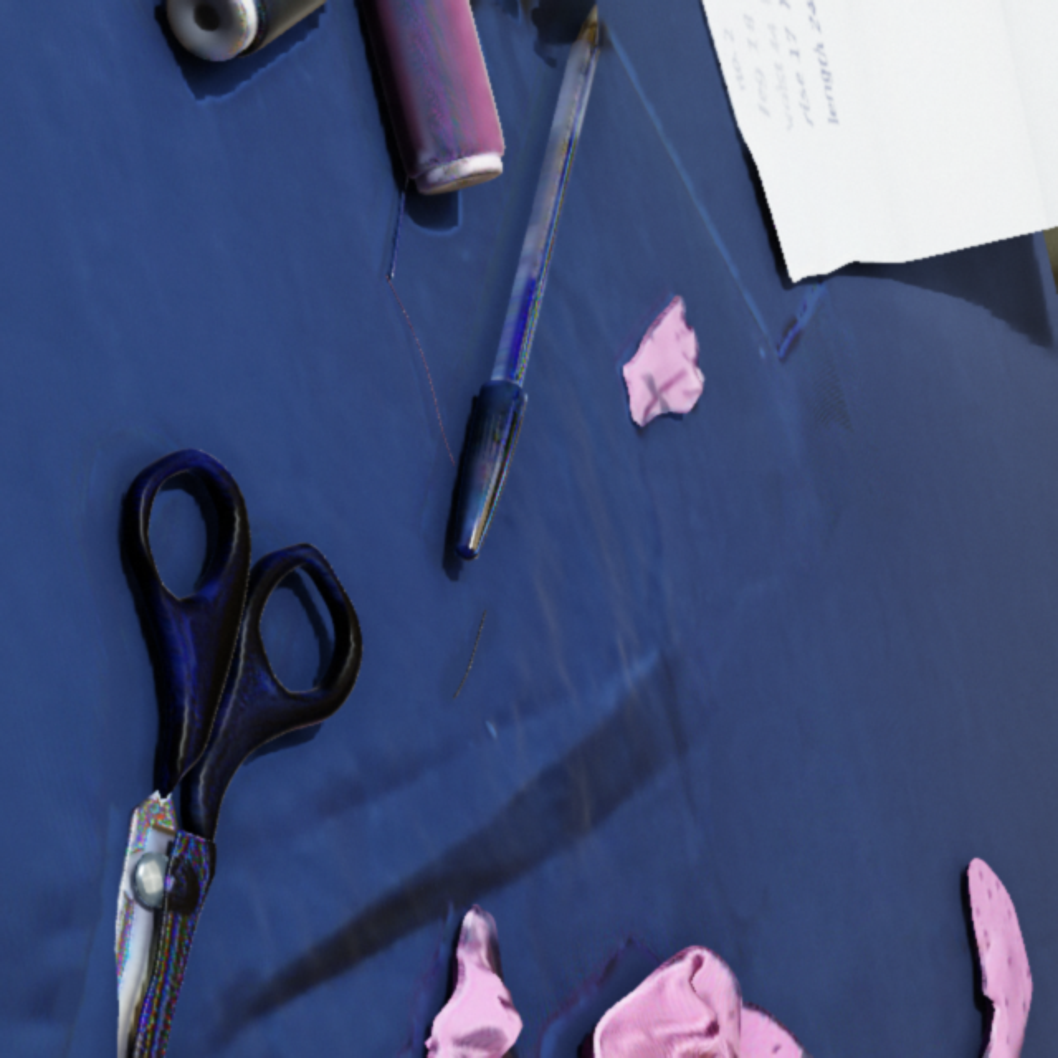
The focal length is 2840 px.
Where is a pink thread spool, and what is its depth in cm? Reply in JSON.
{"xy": [414, 45], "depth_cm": 61.6}
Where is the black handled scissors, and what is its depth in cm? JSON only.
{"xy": [161, 883], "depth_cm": 51.7}
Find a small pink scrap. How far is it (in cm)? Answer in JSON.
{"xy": [670, 377], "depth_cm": 70.8}
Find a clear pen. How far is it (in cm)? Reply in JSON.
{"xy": [506, 357], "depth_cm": 63.9}
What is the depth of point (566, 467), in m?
0.67
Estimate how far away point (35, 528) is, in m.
0.51
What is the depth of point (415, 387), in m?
0.62
